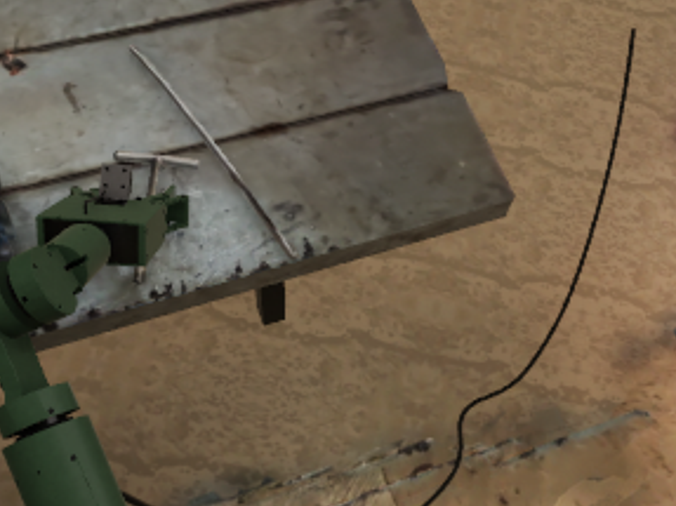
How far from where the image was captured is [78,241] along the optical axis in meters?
0.687

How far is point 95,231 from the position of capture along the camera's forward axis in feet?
2.379

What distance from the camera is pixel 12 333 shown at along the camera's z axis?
2.052 feet

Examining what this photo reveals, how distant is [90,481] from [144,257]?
0.740 ft

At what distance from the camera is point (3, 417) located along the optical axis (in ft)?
1.991

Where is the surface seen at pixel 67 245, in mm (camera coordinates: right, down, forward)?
(-206, -3, 667)

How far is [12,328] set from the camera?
621 millimetres

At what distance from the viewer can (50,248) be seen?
2.184ft

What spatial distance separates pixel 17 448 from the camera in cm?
59.9

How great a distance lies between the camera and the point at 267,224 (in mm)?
980

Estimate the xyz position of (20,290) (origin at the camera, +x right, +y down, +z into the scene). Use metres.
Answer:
(-0.221, 0.028, 0.610)

